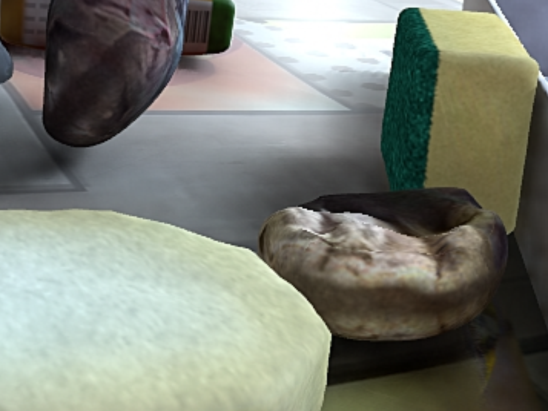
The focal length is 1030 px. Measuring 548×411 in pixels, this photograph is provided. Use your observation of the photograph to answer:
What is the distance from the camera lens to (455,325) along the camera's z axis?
0.603ft

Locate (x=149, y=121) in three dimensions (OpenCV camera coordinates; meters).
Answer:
(-0.034, -0.023, 0.287)

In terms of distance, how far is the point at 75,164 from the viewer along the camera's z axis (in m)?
0.253

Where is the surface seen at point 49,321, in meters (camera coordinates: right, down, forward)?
(-0.031, 0.016, 0.144)

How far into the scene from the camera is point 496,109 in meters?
0.230

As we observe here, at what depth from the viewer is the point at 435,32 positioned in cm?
24.7

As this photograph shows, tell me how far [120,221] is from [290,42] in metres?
0.240

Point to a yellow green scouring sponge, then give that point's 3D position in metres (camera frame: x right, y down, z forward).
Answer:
(427,124), at (0.035, -0.018, 0.231)

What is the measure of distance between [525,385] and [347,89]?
182 millimetres

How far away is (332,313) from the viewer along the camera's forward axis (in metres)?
0.179

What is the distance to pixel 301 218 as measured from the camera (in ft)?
0.628

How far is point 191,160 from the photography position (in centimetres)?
26.6

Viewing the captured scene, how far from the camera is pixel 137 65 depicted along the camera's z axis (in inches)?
8.95
